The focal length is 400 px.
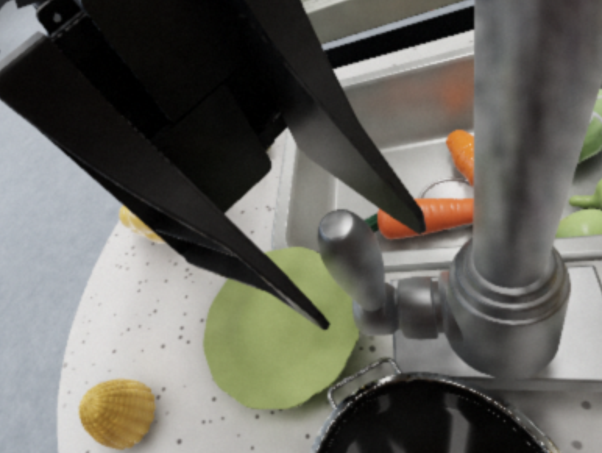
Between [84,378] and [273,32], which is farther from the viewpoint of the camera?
[84,378]

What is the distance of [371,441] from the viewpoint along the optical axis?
0.533ft

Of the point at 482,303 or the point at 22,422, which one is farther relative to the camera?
the point at 22,422

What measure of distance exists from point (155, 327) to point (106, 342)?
0.136 feet

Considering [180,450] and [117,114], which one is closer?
[117,114]

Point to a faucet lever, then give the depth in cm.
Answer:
[361, 266], 13.6 cm

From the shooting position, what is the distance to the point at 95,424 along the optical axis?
0.687 feet

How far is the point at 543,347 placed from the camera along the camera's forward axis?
0.155m

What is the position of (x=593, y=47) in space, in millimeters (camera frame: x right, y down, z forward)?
(45, -28, 68)

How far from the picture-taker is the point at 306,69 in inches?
5.29

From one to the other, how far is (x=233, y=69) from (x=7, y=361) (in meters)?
1.316

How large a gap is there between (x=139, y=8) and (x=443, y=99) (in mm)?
279

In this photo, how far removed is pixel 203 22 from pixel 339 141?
6.3 centimetres

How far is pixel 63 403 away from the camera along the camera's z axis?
0.857 ft

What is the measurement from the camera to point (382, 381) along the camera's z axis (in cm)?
17.5

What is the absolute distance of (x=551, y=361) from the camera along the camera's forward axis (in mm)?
175

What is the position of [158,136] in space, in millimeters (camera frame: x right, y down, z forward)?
(-56, -34, 150)

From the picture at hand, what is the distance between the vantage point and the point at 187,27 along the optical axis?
13.6cm
